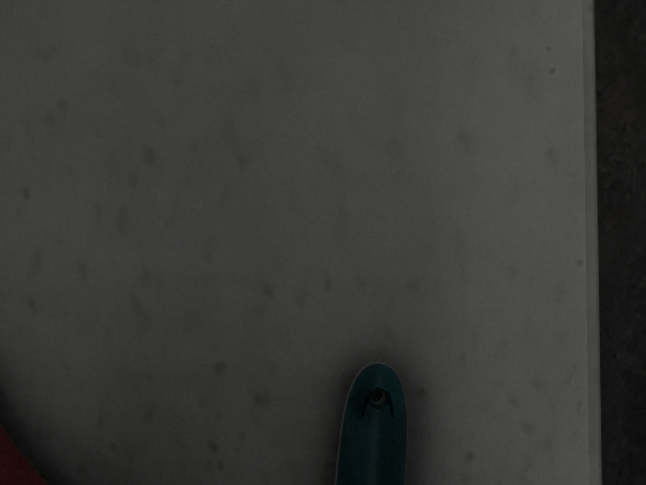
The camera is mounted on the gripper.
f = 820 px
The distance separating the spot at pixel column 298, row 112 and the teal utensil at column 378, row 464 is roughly 0.090 m.
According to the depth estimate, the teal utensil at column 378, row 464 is 0.189 m from the camera.
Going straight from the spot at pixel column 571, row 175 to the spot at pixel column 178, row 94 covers 0.103 m.
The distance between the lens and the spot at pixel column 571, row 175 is 0.196 m.
